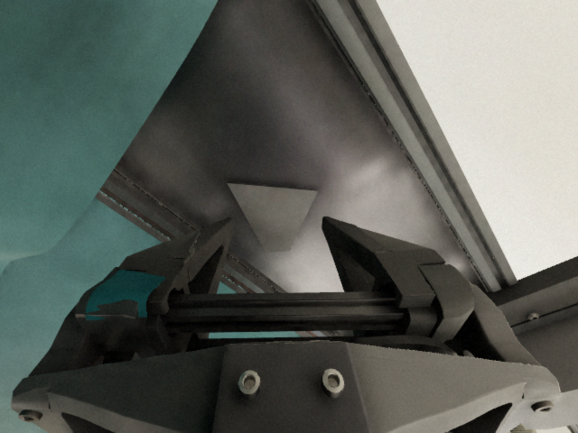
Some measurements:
sideways offset the plate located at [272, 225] vs gripper
[millimeters] -> left by 4
pointing line of jaws within 30 mm of point [215, 136]
(Y/N) -> N
What distance is point [426, 245] from the robot's fingertips in millimeters? Leave out the unit. -> 135
whats the distance to point [283, 38] from the gripper fingers
[millimeters] Leave out the unit. -> 107
